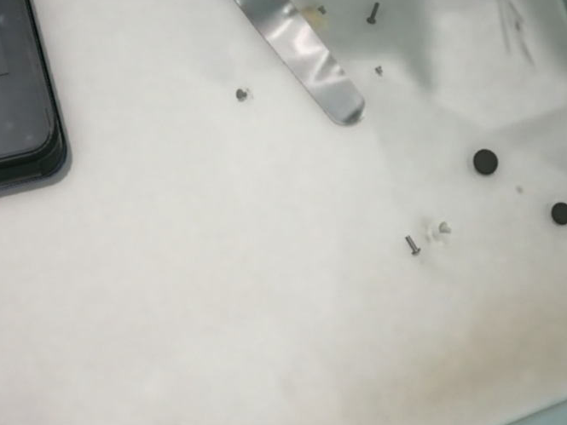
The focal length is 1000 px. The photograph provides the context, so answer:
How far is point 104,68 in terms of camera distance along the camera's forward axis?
0.40 m

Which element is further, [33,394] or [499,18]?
[499,18]

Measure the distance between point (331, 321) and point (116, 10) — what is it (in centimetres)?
15.4

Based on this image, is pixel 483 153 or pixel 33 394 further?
pixel 483 153

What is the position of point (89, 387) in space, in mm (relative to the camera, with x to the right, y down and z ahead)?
(-74, 67, 378)

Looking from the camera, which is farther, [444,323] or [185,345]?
[444,323]

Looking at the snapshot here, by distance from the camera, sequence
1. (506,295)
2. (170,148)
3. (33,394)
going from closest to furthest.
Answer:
(33,394), (170,148), (506,295)

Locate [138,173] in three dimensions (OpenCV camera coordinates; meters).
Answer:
(-0.058, -0.016, 0.394)

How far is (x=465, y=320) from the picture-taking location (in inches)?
16.54

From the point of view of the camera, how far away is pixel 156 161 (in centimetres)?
39.7

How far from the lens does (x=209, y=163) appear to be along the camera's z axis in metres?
0.40

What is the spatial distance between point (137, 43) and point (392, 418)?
0.18 metres

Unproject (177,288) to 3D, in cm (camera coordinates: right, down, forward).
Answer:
(-4.2, 3.0, 39.2)

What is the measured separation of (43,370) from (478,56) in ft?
0.74

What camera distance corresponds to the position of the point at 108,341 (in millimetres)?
383

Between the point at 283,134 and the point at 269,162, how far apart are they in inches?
0.52

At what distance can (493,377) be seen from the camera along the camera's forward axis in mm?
420

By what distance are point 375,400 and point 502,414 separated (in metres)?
0.06

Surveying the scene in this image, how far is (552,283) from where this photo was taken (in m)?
0.43

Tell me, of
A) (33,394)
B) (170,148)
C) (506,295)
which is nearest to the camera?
(33,394)

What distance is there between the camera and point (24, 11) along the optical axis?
37.5 cm

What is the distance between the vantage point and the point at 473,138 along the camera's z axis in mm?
433

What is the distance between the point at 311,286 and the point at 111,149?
98 millimetres
